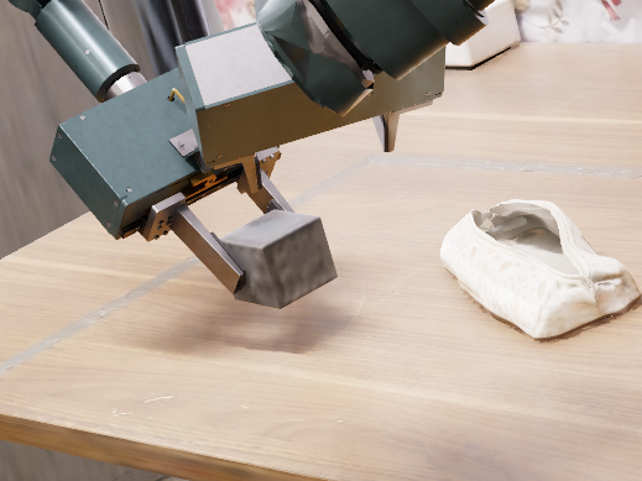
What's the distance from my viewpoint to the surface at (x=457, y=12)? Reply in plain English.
It's 100 cm away.

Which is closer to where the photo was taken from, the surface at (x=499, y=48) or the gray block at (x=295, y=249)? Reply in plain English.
The gray block at (x=295, y=249), I think.

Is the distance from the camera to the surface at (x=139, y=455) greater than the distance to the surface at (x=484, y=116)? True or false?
False

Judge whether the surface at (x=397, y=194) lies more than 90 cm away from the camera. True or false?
True

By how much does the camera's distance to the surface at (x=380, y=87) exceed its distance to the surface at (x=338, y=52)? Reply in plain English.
Depth difference is 51 cm.

